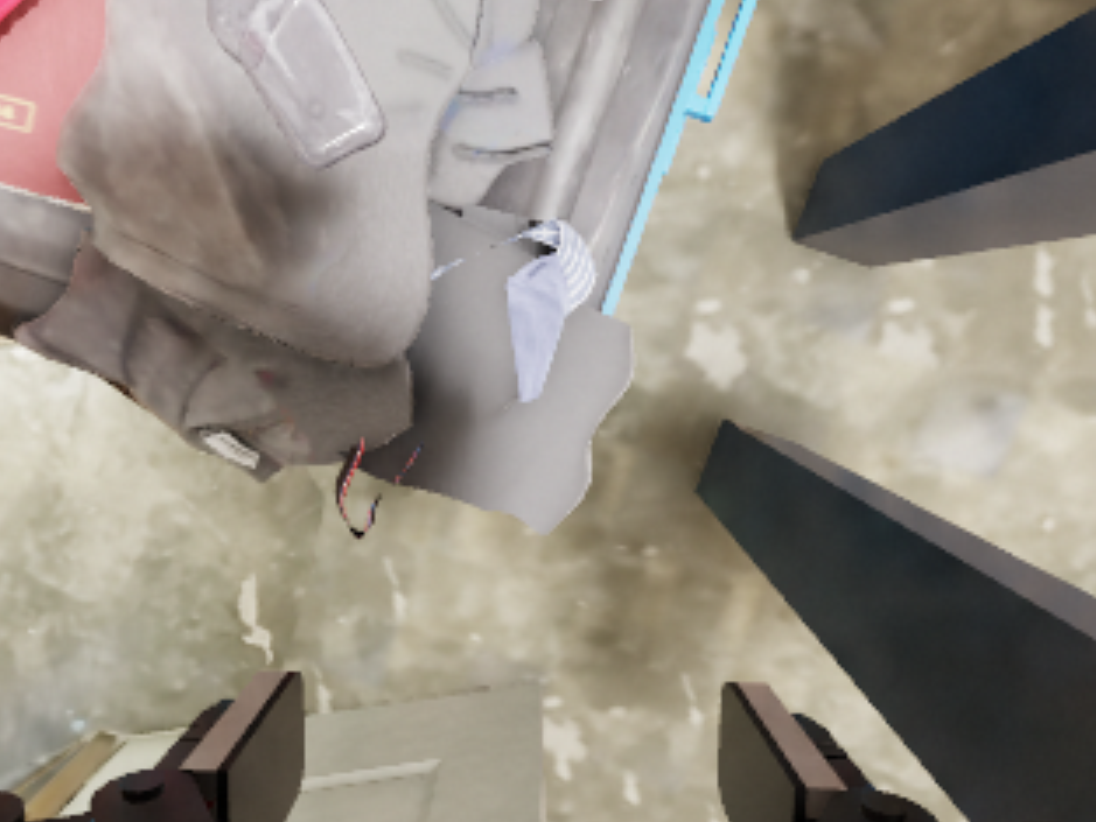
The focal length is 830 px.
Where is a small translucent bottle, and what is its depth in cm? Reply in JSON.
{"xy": [292, 19], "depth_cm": 29.0}
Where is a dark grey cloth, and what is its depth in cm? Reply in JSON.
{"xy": [166, 285], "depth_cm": 32.2}
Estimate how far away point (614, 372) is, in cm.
39.1
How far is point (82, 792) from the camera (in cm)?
144.7
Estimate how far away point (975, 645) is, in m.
0.572
